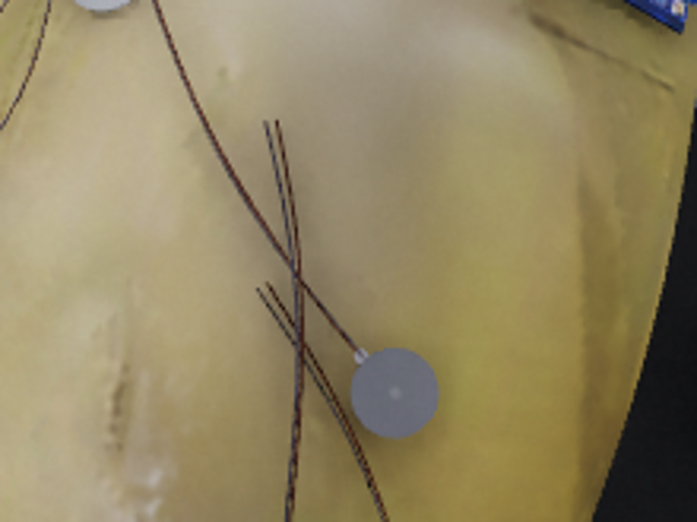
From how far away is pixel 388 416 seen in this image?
0.109m

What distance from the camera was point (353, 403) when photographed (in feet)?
0.356

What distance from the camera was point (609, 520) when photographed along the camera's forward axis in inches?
24.48

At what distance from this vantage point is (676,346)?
0.644 metres
